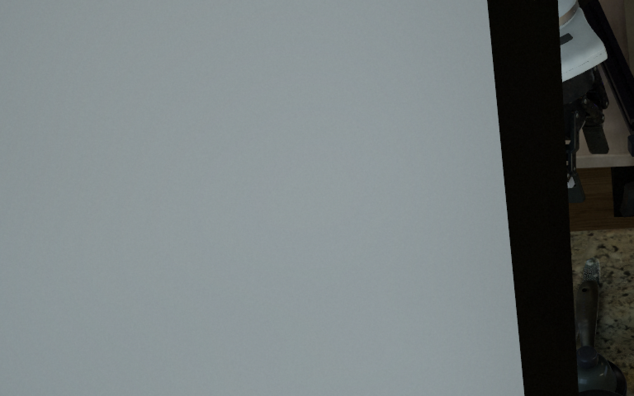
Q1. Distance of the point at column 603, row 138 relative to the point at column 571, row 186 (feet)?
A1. Around 0.3 ft.

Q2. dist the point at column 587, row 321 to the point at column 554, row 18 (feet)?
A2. ~3.2 ft

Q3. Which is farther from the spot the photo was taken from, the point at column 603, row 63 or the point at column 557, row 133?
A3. That would be the point at column 603, row 63.

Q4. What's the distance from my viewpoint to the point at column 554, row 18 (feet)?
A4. It's 1.8 ft away.

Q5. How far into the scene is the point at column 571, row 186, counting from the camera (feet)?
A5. 4.4 ft from the camera.

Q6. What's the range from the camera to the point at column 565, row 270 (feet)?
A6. Roughly 2.1 ft.

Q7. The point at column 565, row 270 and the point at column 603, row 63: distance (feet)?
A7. Roughly 4.4 ft.

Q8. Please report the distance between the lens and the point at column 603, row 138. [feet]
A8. 4.6 ft from the camera.

